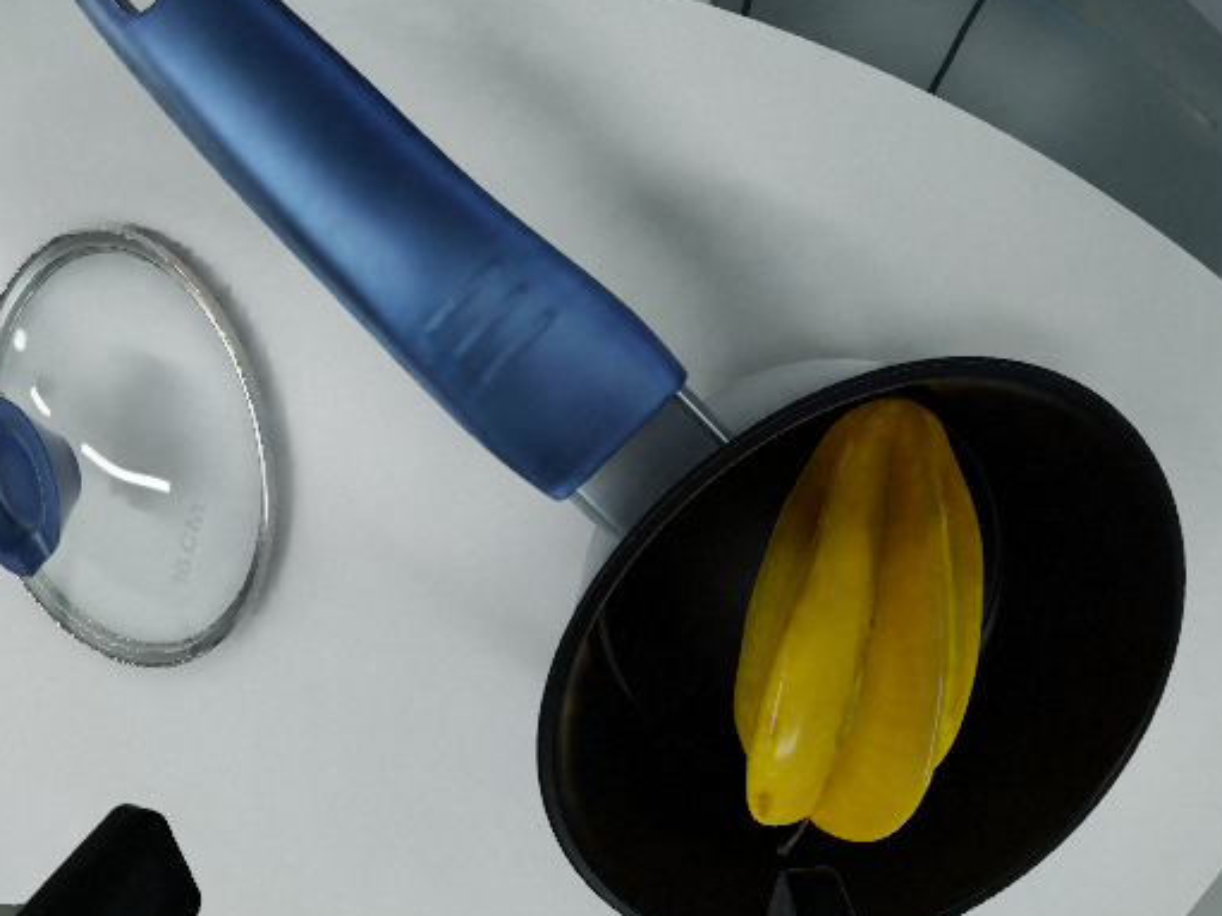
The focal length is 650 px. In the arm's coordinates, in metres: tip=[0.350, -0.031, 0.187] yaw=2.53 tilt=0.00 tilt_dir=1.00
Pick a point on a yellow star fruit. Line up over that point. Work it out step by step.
Yellow star fruit: at (871, 553)
Spot straight below the gripper: (543, 546)
Error right in the picture ≈ 0.088 m
Error up in the picture ≈ 0.014 m
Picture right, in the arm's axes = (cos(yaw), sin(yaw)) = (cos(2.53), sin(2.53)) = (-0.819, 0.574)
Picture up, in the arm's axes = (-sin(yaw), cos(yaw)) = (-0.574, -0.819)
Move = error right * picture right + error up * picture up = 0.088 * (-0.819, 0.574) + 0.014 * (-0.574, -0.819) = (-0.080, 0.039) m
Target = tip + move = (0.350, -0.031) + (-0.080, 0.039) = (0.270, 0.008) m
Length of the move = sqrt((-0.080)^2 + 0.039^2) = 0.089 m
Lined up before moving (within 0.02 m)? 0.089 >= 0.02, so no
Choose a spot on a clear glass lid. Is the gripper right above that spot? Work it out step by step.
Clear glass lid: at (175, 477)
Spot straight below the gripper: (543, 546)
Error right in the picture ≈ -0.121 m
Error up in the picture ≈ 0.025 m
Picture right, in the arm's axes = (cos(yaw), sin(yaw)) = (cos(2.53), sin(2.53)) = (-0.819, 0.574)
Picture up, in the arm's axes = (-sin(yaw), cos(yaw)) = (-0.574, -0.819)
Move = error right * picture right + error up * picture up = -0.121 * (-0.819, 0.574) + 0.025 * (-0.574, -0.819) = (0.085, -0.090) m
Target = tip + move = (0.350, -0.031) + (0.085, -0.090) = (0.435, -0.121) m
Length of the move = sqrt(0.085^2 + (-0.090)^2) = 0.124 m
Lined up (within 0.02 m)? 0.124 >= 0.02, so no
